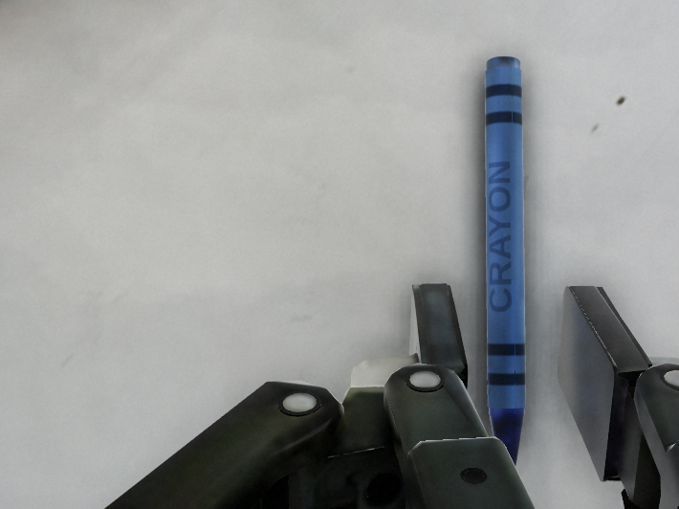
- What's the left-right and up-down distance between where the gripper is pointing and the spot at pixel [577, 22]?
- That's 0.021 m to the right and 0.056 m up.
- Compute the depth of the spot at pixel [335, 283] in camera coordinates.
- I'd say 0.182 m.
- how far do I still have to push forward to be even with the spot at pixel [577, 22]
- Roughly 0.039 m ahead of the tips.
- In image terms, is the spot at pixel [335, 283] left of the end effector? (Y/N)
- Y
